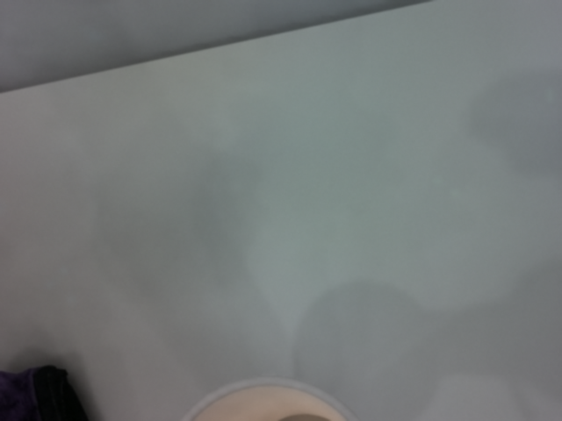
### Now determine: the surface at (228, 416) or the surface at (311, 413), which is farther from the camera?
the surface at (311, 413)

### Quick check: how far is the surface at (233, 390) from the surface at (191, 25)?
around 28 centimetres

### distance from camera to the surface at (233, 390)?
around 18 centimetres

